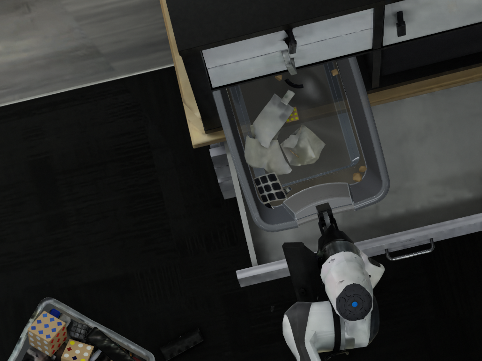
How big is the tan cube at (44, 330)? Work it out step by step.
Physical span ≈ 9.4 cm
Opposite edges: (33, 321), (61, 345)
Span in the image = √((61 - 33)² + (345 - 321)²) = 37 px
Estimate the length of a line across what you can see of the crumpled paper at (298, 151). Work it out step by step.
Physical span ≈ 8.2 cm
Opposite edges: (289, 161), (316, 134)
Span in the image = √((316 - 289)² + (161 - 134)²) = 38 px
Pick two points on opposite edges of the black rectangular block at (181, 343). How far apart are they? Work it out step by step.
Physical span ≈ 10.9 cm
Opposite edges: (163, 354), (200, 333)
Span in the image = √((200 - 163)² + (354 - 333)²) = 43 px
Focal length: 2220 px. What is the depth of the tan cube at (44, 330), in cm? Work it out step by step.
Distance = focal length × physical span / span in the image = 2220 × 9.4 / 37 = 564.0 cm
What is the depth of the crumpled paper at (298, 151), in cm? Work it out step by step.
Distance = focal length × physical span / span in the image = 2220 × 8.2 / 38 = 479.1 cm
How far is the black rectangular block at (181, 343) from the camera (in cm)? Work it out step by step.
Distance = focal length × physical span / span in the image = 2220 × 10.9 / 43 = 562.7 cm
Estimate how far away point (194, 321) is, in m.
5.619
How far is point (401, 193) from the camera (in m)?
4.930
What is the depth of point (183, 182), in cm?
567.9
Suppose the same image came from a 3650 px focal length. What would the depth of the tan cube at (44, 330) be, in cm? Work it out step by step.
Distance = focal length × physical span / span in the image = 3650 × 9.4 / 37 = 927.3 cm
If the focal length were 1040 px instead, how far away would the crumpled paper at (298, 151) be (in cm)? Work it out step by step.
Distance = focal length × physical span / span in the image = 1040 × 8.2 / 38 = 224.4 cm
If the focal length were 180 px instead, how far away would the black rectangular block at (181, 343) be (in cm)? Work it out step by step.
Distance = focal length × physical span / span in the image = 180 × 10.9 / 43 = 45.6 cm
